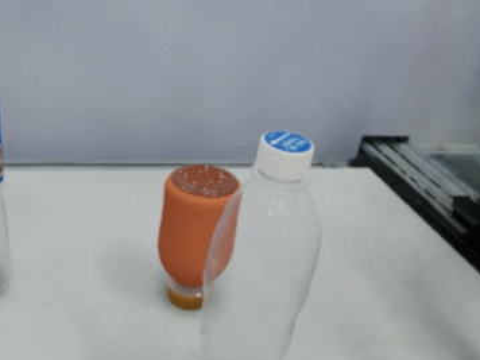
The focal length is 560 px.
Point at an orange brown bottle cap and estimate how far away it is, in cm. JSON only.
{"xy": [181, 302], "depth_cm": 48.7}
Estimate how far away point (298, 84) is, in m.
0.811
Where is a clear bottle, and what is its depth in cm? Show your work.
Location: (259, 306)
Opposite edges: (203, 270), (307, 296)
Apparent size = √((307 − 203)² + (296 − 270)²) = 107 px
Actual size ≈ 6.4 cm
Distance from the camera = focal length × actual size ÷ apparent size = 560 × 6.4 ÷ 107 = 33.5 cm
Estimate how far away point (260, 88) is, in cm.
79.7
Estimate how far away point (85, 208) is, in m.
0.609
